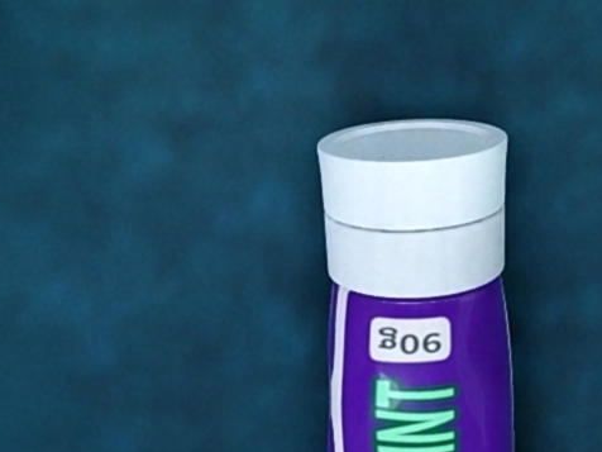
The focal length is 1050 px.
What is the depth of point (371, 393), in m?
0.190
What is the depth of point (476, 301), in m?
0.184
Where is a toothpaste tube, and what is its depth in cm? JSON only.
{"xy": [392, 247], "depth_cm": 17.6}
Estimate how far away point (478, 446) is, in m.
0.196
